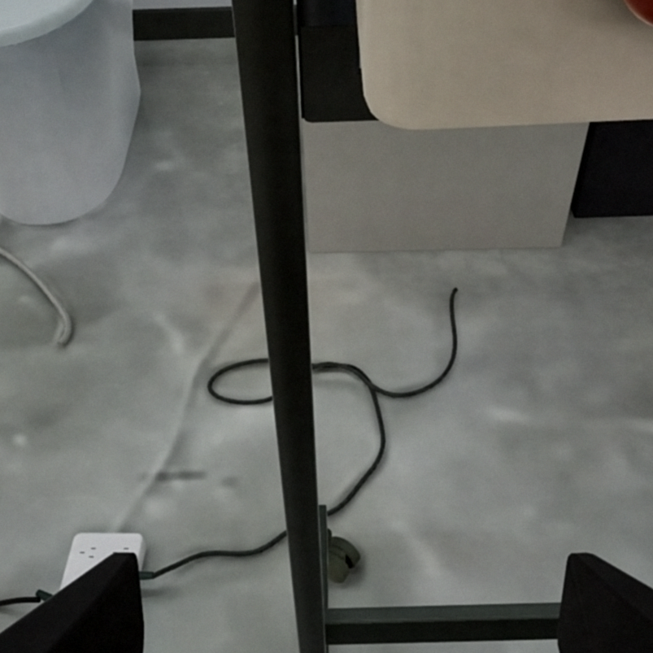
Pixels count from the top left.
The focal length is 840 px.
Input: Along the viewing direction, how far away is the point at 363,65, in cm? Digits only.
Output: 19.7
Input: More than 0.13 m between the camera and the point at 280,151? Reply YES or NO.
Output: YES
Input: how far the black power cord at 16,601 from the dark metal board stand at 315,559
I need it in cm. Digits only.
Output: 65.0
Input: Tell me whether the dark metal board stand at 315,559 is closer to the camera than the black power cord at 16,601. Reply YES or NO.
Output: YES
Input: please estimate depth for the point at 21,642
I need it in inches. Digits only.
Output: 2.9
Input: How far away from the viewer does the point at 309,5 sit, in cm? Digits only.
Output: 27.4
